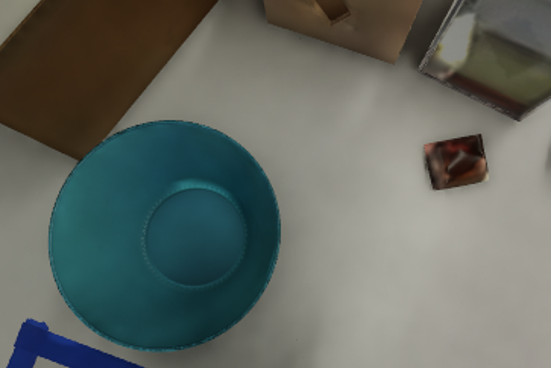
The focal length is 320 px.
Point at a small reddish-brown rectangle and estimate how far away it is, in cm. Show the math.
Pixel: (443, 161)
Edges: (452, 138), (461, 186)
Apparent size = √((461 − 452)² + (186 − 138)²) = 49 px
Physical size ≈ 4.6 cm
Distance from the camera = focal length × physical size / apparent size = 320 × 4.6 / 49 = 30.0 cm
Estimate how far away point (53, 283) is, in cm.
30.3
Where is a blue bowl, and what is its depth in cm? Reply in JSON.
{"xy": [152, 263], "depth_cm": 30.2}
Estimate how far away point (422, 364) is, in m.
0.291
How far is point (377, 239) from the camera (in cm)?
30.4
